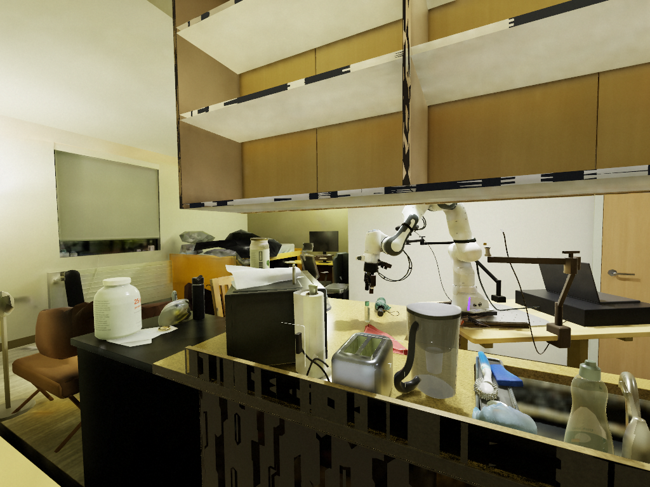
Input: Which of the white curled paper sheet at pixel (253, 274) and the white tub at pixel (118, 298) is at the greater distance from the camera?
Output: The white tub
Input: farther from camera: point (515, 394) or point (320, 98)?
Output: Point (515, 394)
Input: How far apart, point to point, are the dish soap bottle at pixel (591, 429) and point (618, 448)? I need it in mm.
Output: 535 mm
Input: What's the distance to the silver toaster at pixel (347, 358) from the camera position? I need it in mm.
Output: 771 mm
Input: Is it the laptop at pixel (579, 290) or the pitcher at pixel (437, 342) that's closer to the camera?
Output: The pitcher
